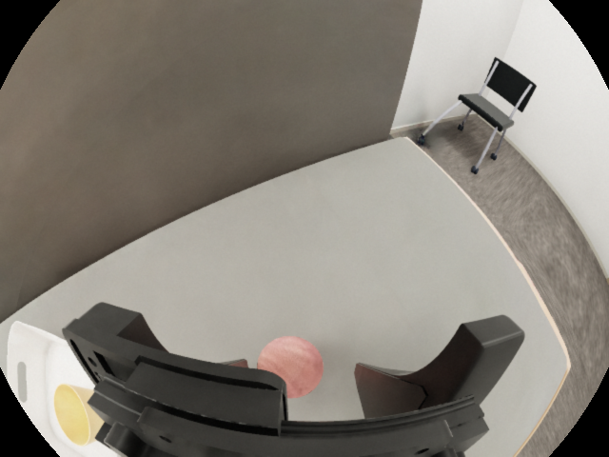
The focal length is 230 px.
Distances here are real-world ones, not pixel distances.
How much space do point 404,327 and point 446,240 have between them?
150 mm

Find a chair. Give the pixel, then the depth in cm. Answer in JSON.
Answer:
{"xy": [497, 123], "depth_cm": 117.5}

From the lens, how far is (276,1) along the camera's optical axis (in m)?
0.169

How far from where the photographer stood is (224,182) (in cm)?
36.1

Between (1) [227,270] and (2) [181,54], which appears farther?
(1) [227,270]

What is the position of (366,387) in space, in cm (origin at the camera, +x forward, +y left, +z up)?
(10.7, -3.6, -9.1)

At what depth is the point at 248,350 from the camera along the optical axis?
0.743 feet

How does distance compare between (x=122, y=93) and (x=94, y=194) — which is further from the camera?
(x=94, y=194)

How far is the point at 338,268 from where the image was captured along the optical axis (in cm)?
28.0

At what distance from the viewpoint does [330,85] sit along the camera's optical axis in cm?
30.4

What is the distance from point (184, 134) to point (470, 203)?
0.473m

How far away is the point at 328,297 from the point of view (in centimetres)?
26.1

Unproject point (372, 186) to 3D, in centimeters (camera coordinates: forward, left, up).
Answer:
(35.1, -10.8, 6.7)

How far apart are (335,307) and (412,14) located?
46.3 cm

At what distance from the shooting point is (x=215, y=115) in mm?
261

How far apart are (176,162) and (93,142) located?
0.126 meters

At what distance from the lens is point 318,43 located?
9.37 inches

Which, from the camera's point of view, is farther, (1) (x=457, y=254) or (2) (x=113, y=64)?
(1) (x=457, y=254)
